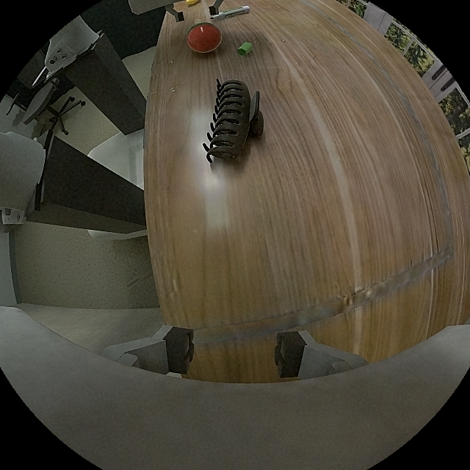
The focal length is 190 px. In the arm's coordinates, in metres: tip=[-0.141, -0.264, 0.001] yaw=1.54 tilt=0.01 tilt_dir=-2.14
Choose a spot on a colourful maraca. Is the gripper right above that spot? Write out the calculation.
Colourful maraca: pixel (210, 32)
Spot straight below the gripper: (236, 295)
Error right in the picture ~ -0.053 m
Error up in the picture ~ 0.347 m
Picture right, in the arm's axes = (cos(yaw), sin(yaw)) = (cos(1.54), sin(1.54)) = (0.031, 1.000)
Picture up, in the arm's axes = (-sin(yaw), cos(yaw)) = (-1.000, 0.031)
Move = error right * picture right + error up * picture up = -0.053 * (0.031, 1.000) + 0.347 * (-1.000, 0.031) = (-0.349, -0.042) m
Target = tip + move = (-0.141, -0.264) + (-0.349, -0.042) = (-0.490, -0.306) m
Distance to move = sqrt((-0.349)**2 + (-0.042)**2) = 0.352 m
Lined up (within 0.02 m)? 0.352 >= 0.02, so no
